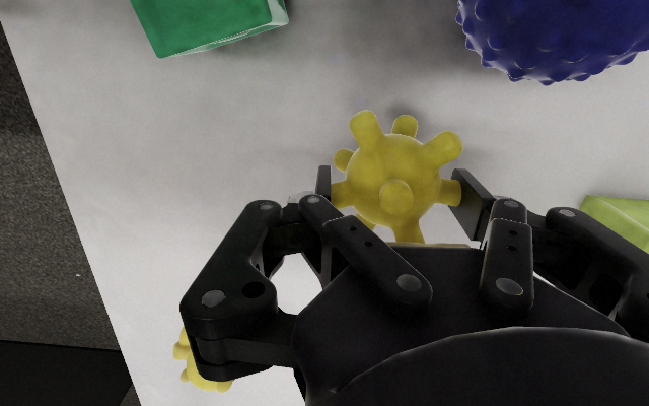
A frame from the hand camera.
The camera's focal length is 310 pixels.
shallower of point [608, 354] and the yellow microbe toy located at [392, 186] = point [608, 354]
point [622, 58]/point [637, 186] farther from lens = point [637, 186]
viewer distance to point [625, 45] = 11 centimetres
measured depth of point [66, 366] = 127 centimetres
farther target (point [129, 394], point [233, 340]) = point [129, 394]
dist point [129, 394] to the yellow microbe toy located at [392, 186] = 196 centimetres
